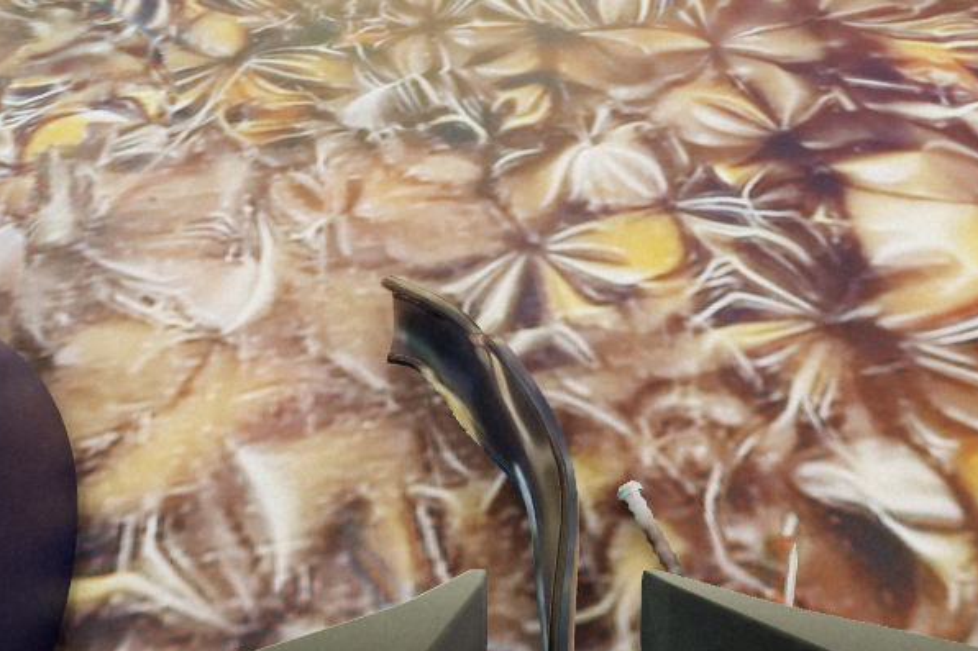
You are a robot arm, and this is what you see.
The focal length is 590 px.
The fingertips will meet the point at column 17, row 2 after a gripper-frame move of 198 millimeters left, 158 millimeters up and 147 millimeters forward.
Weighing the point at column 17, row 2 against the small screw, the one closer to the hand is the small screw.
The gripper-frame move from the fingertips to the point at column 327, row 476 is 48 millimeters left, 10 millimeters up and 36 millimeters forward.
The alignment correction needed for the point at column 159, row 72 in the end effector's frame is 129 millimeters left and 123 millimeters up.
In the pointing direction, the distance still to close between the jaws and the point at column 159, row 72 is 121 millimeters.
